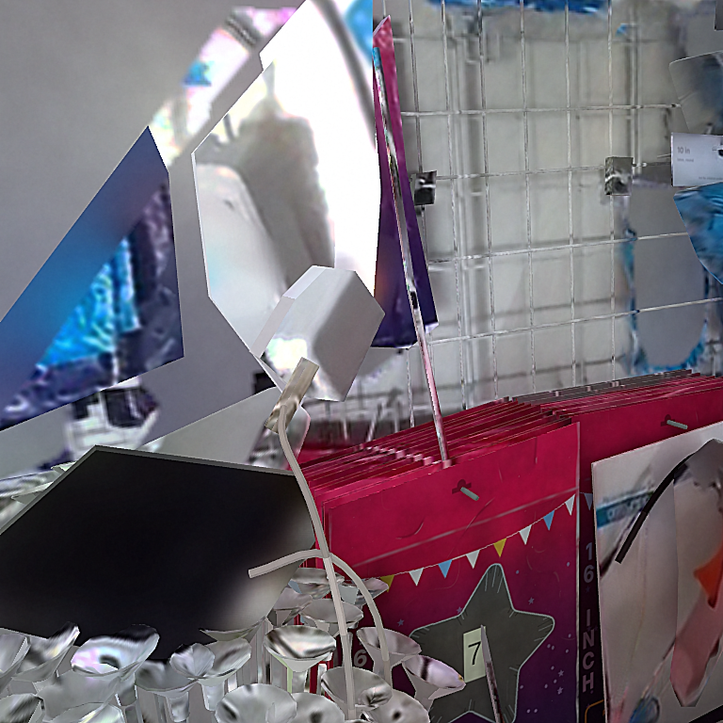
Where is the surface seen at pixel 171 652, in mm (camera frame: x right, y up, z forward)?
(-84, -129, 318)

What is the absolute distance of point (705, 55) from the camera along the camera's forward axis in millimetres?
546

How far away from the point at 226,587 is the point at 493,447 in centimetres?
18.3

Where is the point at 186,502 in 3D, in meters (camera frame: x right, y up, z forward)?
(-0.075, -0.060, 0.309)

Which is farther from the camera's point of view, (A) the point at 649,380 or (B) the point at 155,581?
(A) the point at 649,380

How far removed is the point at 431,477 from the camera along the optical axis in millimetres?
409

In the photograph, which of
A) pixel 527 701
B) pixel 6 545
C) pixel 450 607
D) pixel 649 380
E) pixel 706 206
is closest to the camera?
pixel 6 545

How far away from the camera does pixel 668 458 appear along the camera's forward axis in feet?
1.572

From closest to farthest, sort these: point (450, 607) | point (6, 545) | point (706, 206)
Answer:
point (6, 545) < point (450, 607) < point (706, 206)

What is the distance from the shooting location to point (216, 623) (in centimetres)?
32.3

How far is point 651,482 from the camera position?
47.6 cm

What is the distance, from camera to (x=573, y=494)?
44.4 cm

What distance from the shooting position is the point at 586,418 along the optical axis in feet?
1.538

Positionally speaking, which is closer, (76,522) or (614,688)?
(76,522)

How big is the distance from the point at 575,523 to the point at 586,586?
64mm

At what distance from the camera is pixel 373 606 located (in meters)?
0.337

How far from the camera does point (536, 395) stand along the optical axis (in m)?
0.522

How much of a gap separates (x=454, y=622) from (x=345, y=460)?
4.63 inches

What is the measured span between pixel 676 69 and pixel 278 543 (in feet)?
1.563

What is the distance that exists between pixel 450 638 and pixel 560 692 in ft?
0.310

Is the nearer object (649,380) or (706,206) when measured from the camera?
(706,206)

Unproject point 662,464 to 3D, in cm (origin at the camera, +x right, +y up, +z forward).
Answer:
(20.0, -6.8, 47.8)

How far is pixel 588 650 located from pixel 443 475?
18.6 centimetres
